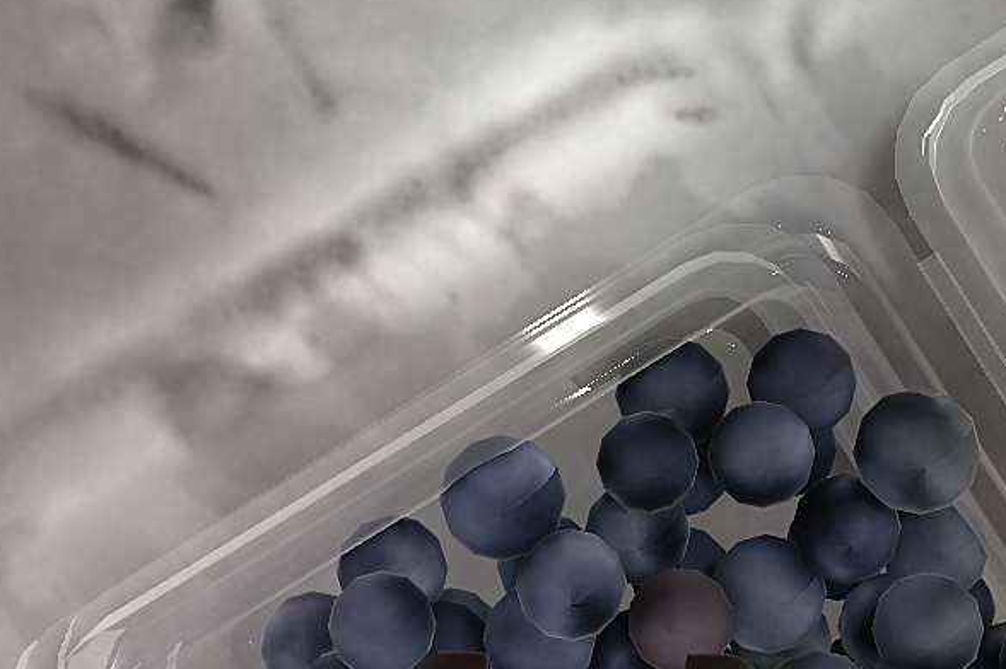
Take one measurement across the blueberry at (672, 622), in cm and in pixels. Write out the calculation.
Physical size ≈ 1.2 cm
Edge pixels: (634, 643), (724, 595)
Size in pixels = √((724 - 634)² + (643 - 595)²) = 102 px
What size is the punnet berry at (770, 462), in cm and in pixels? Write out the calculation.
Physical size ≈ 1.3 cm
Edge pixels: (724, 416), (799, 491)
Size in pixels = √((799 - 724)² + (491 - 416)²) = 106 px
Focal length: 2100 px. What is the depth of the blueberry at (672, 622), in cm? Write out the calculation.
Depth = focal length · physical size / size in pixels = 2100 · 1.2 / 102 = 24.7 cm
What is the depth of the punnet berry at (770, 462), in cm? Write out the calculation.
Depth = focal length · physical size / size in pixels = 2100 · 1.3 / 106 = 25.8 cm
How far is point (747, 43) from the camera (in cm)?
27.0
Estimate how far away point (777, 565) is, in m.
0.256
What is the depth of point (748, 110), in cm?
27.2
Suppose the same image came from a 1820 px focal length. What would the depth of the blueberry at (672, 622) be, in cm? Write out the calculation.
Depth = focal length · physical size / size in pixels = 1820 · 1.2 / 102 = 21.4 cm
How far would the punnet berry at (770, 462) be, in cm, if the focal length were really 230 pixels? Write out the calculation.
Depth = focal length · physical size / size in pixels = 230 · 1.3 / 106 = 2.8 cm
